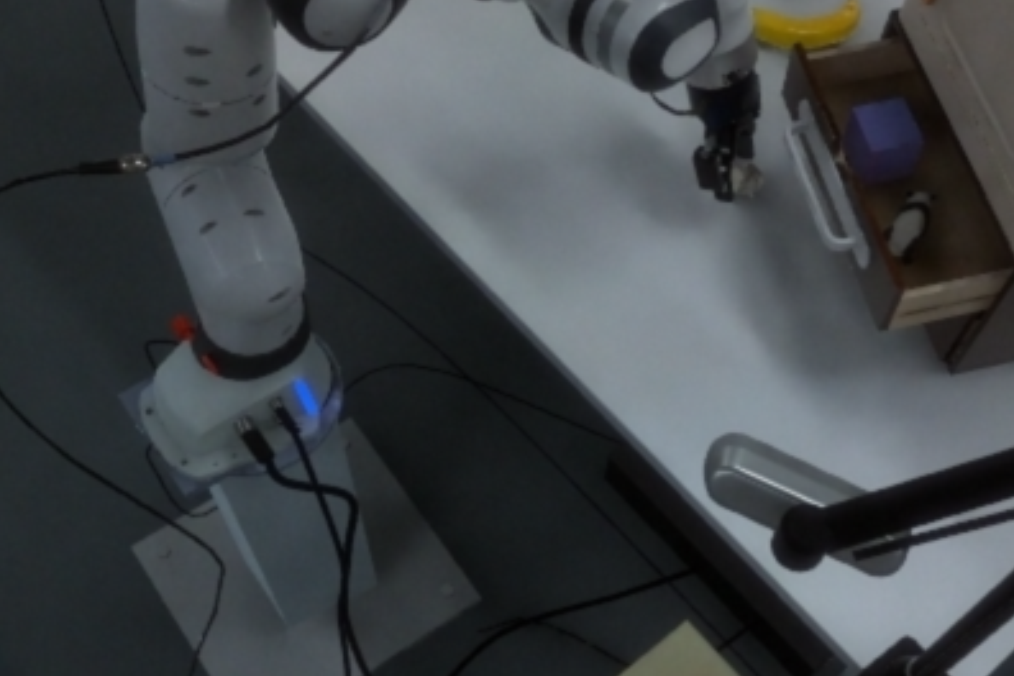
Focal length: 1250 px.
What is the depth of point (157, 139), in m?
1.069
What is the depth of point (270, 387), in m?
1.391
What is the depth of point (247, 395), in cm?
138.4
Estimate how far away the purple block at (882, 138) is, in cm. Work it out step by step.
Actual size: about 8.4 cm
Edge pixels: (873, 102), (892, 179)
Size in the image = sqrt((892 - 873)^2 + (179 - 102)^2) = 79 px
Distance from the camera = focal length * actual size / size in the image = 1250 * 8.4 / 79 = 132.9 cm
